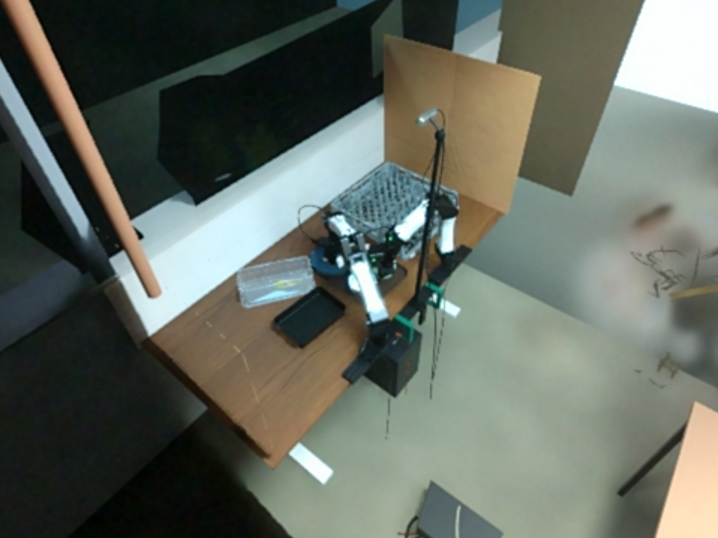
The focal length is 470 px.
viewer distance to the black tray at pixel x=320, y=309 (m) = 2.03
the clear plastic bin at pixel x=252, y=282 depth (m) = 2.13
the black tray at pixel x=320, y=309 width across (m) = 0.27
